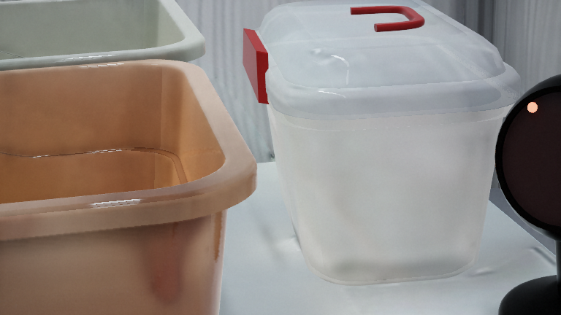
- sensor-to-translucent plastic box located at (394,129) distance: 595 mm.
- depth of the point at (203,289): 363 mm.
- proximity winner the point at (157,109) vs the point at (108,203): The point at (108,203).
